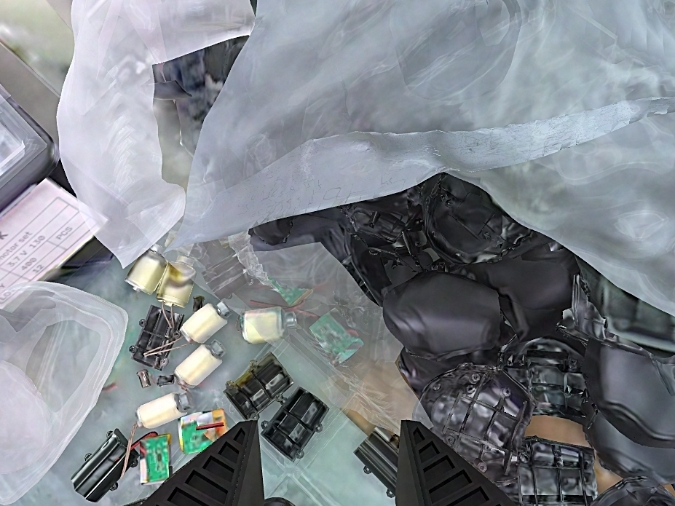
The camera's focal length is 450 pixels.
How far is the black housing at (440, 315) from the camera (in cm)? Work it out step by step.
Physical size ~ 6.0 cm
Endpoints: (383, 315), (500, 315)
Size in pixels = 500 - 383 = 117 px
Distance = focal length * physical size / size in pixels = 450 * 6.0 / 117 = 23.1 cm
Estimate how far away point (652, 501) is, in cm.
23.6
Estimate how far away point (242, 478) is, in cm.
9.2
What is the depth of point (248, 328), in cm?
29.0
